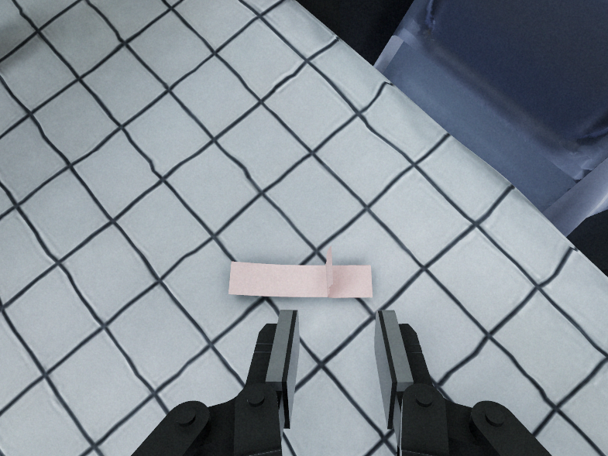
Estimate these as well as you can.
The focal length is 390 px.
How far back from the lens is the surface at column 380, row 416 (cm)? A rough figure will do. Roughly 20 centimeters from the viewpoint.
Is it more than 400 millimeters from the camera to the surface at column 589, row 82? No
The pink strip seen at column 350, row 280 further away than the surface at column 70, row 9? No
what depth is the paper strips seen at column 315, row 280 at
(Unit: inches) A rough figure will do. That's 8 inches.
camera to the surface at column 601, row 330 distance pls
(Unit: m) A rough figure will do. Looks like 0.19 meters.
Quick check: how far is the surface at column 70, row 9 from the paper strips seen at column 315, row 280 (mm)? I get 248 millimeters.
